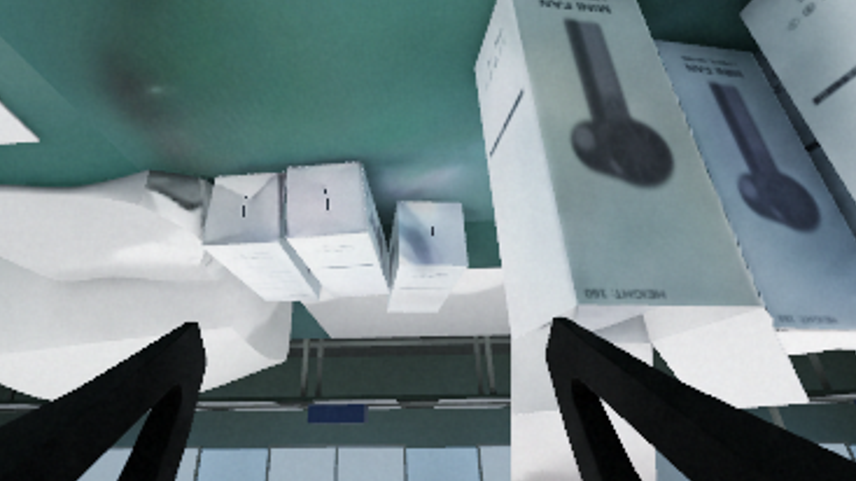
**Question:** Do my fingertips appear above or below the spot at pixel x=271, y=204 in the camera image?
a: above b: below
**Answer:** b

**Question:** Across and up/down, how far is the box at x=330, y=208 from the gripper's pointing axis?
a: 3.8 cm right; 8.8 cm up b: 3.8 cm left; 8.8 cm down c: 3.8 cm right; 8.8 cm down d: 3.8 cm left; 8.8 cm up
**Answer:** b

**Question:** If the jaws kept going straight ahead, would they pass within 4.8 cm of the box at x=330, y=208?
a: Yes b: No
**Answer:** b

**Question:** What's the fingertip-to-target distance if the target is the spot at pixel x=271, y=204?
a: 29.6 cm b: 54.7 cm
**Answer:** a

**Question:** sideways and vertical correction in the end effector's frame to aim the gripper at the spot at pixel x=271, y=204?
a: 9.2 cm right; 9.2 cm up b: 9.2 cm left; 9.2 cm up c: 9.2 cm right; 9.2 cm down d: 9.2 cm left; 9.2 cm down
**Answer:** d

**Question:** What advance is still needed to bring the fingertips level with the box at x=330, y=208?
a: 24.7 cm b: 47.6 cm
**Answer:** a

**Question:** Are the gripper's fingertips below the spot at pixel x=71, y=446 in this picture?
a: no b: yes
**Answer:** a

